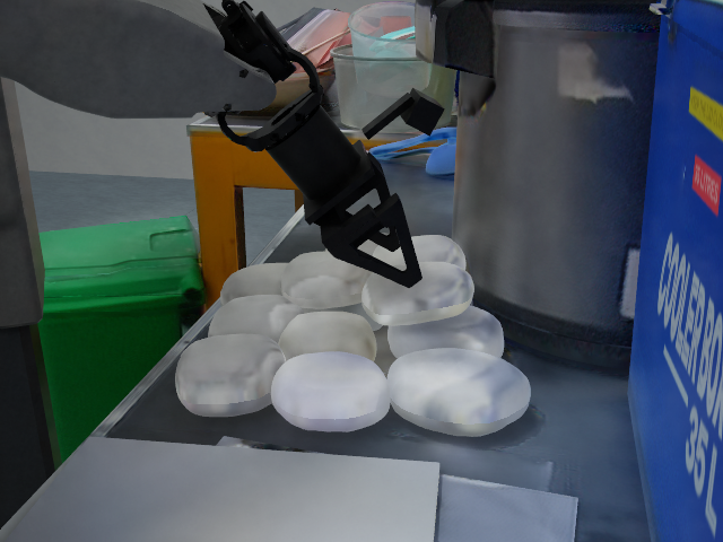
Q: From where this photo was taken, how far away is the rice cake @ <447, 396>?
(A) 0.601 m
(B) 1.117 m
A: A
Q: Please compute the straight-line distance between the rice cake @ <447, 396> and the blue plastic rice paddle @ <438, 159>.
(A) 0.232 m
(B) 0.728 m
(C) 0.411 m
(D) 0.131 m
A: B
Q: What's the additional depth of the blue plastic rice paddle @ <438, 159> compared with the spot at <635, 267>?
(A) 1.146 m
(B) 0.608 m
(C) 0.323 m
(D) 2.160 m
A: B
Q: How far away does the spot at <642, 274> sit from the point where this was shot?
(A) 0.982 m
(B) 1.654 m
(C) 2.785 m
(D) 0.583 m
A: D
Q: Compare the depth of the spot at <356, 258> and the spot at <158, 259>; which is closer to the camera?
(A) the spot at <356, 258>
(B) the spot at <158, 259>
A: A
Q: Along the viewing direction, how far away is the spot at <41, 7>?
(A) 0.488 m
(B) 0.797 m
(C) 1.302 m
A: A
